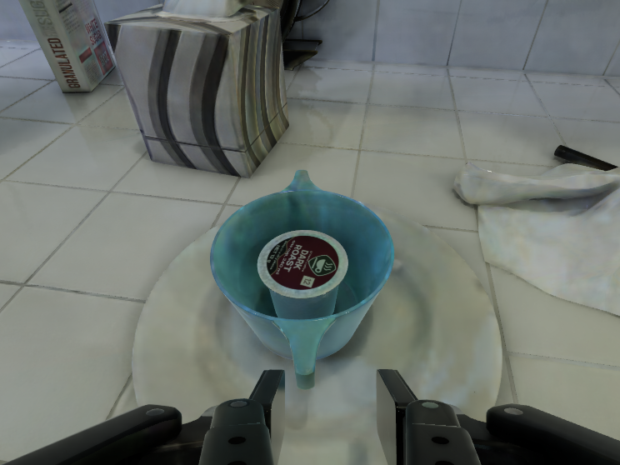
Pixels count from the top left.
Quick one: in the hand's frame, is the small white container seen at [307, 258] up or down from the tool line, and how far, in inches?
Answer:
up by 2.0 inches
Left or right of the gripper: the crumpled napkin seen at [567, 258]?
Answer:
right
In the gripper's camera frame: up or down to point at the crumpled napkin?
Answer:
up
Operator check: the small white container left or right of TCP?
Answer:
left
